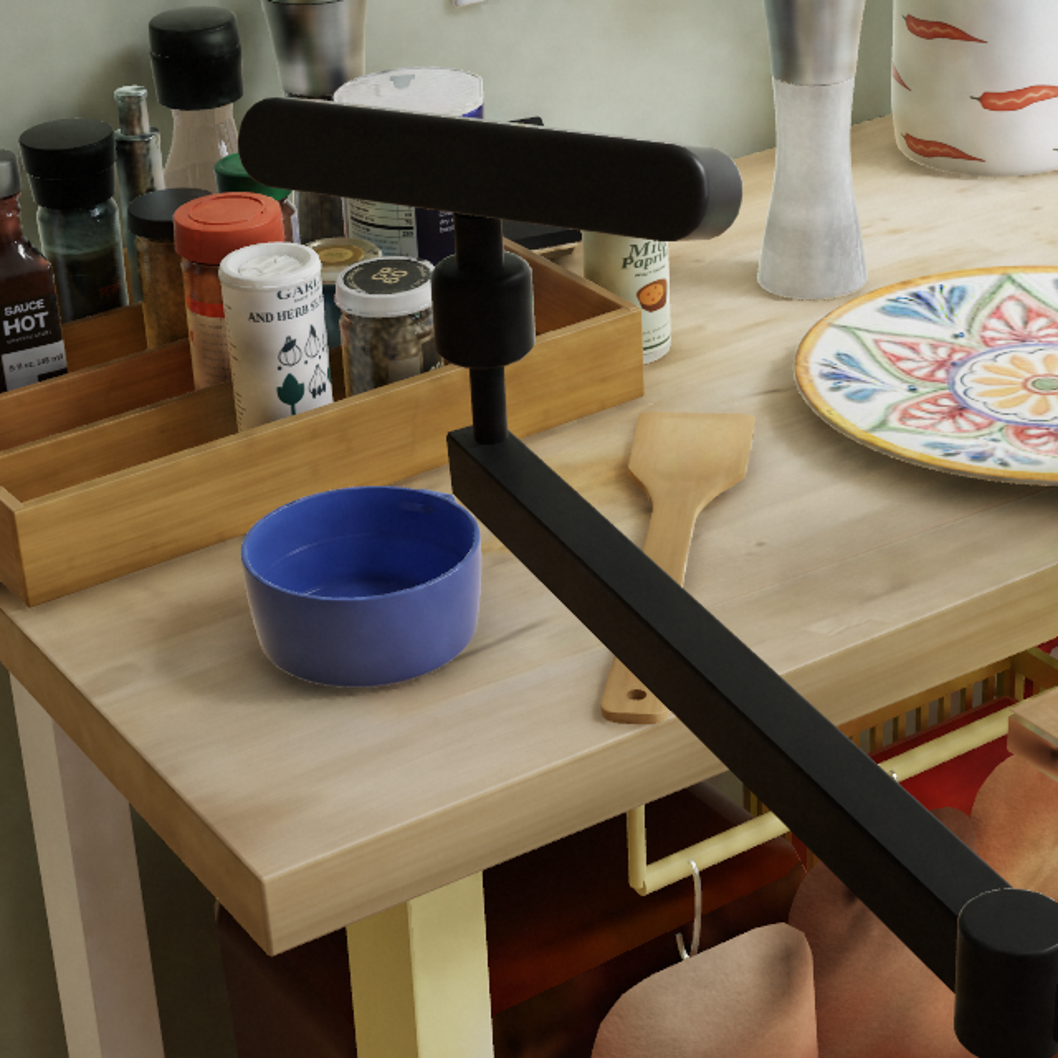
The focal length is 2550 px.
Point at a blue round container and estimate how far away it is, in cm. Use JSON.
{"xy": [316, 556], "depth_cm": 119.3}
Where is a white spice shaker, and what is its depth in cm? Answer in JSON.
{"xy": [288, 323], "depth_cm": 124.4}
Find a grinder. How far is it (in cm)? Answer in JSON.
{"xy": [819, 139], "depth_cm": 144.0}
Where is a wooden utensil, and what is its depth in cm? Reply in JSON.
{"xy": [660, 463], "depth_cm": 128.6}
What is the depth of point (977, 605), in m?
1.173
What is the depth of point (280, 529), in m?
1.175
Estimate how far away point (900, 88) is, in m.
1.649
